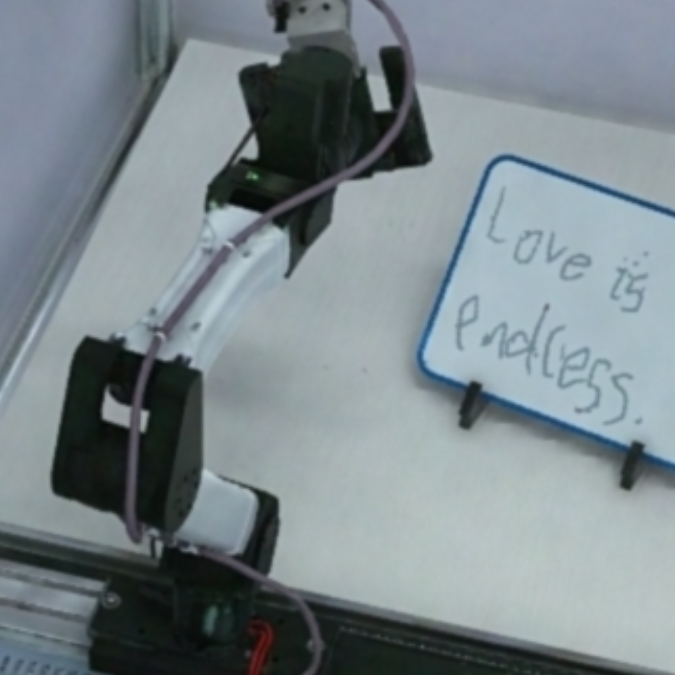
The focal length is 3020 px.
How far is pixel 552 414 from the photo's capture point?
2644mm

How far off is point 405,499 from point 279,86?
48.3 cm

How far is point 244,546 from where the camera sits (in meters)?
2.354

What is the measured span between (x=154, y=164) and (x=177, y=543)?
28.07 inches

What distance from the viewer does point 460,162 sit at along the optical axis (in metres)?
2.941

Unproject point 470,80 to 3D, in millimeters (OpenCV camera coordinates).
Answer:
(134, -259, 3050)

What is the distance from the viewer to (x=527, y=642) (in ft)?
8.163

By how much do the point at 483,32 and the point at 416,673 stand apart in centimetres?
79.9

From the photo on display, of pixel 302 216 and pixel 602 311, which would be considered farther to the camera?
pixel 602 311

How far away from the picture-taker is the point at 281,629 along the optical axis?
96.59 inches

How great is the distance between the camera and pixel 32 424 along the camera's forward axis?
265.9 centimetres

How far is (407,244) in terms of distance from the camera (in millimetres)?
2850

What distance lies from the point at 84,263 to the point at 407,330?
31.2 cm

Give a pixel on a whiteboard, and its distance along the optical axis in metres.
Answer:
[558,277], 2.657 metres

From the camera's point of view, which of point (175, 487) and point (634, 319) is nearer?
point (175, 487)

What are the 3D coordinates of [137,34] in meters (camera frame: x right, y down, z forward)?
(-0.205, -0.311, 3.102)

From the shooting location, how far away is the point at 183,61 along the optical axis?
304.7cm
